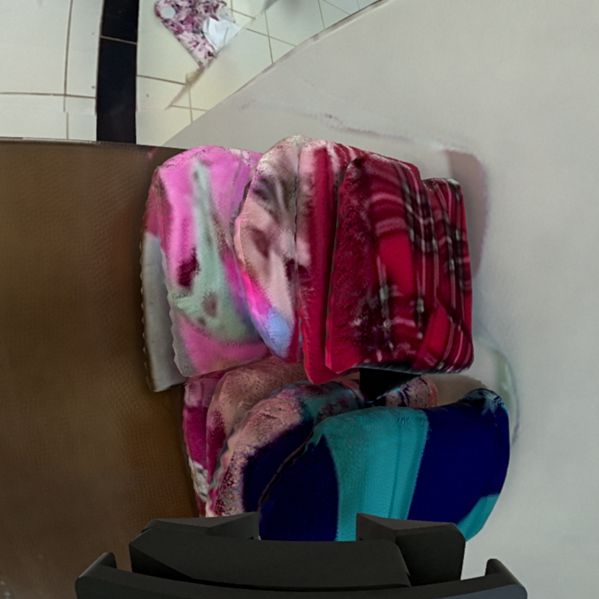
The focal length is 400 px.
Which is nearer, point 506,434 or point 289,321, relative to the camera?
point 289,321

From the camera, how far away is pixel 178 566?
82mm

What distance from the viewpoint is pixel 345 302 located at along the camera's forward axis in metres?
0.200

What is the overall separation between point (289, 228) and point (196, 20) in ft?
4.160

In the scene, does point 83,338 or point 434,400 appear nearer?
point 83,338

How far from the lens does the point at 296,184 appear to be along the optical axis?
9.30 inches

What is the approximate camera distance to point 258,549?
90 mm

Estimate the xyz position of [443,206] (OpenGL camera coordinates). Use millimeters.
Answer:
(102, 65, -267)

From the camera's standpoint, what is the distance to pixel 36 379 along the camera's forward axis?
0.234 meters

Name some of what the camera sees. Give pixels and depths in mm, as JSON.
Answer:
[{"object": "red plaid folded garment", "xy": [388, 241], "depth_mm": 212}, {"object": "mottled folded cloth", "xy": [272, 229], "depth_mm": 228}, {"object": "floral cloth", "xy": [203, 25], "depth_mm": 1102}]

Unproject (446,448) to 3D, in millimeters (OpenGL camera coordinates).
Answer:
(101, -105, -256)

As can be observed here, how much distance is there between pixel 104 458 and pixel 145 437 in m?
0.038

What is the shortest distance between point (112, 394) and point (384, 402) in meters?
0.198

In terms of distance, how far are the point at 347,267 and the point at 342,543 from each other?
136 mm

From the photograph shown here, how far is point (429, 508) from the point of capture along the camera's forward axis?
248 mm

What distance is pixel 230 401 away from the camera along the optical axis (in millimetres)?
260

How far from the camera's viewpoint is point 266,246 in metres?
0.228

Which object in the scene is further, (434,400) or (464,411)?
(434,400)
